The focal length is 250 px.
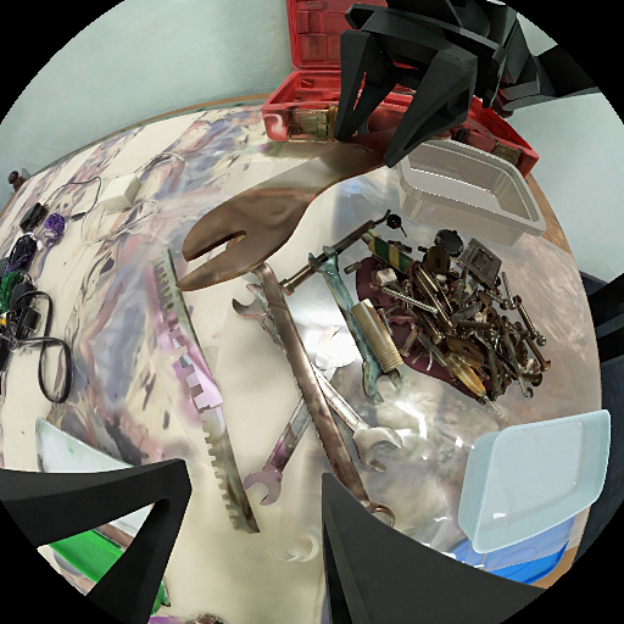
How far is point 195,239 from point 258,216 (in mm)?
30

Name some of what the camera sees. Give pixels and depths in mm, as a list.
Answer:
- rusty ring wrench (297, 351): 179 mm
- large rusty flat wrench (277, 215): 105 mm
- translucent plastic box (483, 472): 124 mm
- open end wrench (291, 432): 169 mm
- toothed metal strip (226, 473): 159 mm
- translucent plastic tray (436, 194): 187 mm

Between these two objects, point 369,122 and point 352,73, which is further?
point 369,122

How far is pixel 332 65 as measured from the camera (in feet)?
1.113

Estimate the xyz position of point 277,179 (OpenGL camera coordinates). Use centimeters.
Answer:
(-1.8, 6.8, -11.7)

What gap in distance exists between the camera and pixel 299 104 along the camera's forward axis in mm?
234

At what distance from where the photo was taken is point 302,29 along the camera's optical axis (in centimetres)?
26.8

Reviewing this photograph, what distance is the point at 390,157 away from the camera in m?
0.122

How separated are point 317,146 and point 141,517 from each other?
48.2cm

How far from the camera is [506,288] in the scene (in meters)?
0.210

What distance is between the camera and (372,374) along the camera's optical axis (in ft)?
0.587

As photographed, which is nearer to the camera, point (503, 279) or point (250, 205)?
point (250, 205)

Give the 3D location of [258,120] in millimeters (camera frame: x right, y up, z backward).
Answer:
(-94, 340, -347)

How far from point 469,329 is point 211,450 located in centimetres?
22.6

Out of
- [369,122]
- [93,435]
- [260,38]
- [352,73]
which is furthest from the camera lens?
[260,38]

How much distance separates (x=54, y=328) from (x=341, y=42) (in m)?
0.430

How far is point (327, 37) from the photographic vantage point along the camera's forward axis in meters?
0.289

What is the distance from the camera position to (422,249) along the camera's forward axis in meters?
0.195
